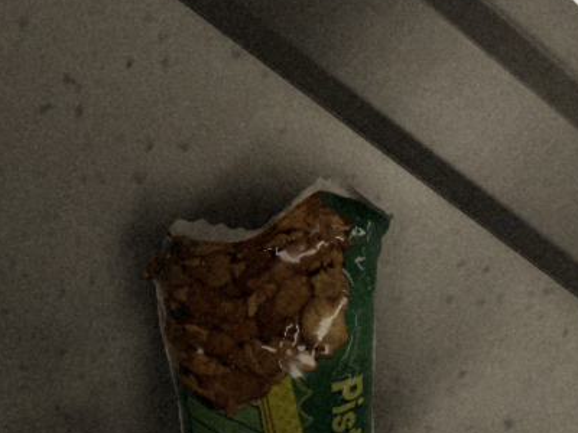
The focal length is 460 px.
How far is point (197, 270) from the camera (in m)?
0.082
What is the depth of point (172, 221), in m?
0.103
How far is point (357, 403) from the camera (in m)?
0.086
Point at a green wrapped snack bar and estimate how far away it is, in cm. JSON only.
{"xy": [309, 338], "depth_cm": 8.0}
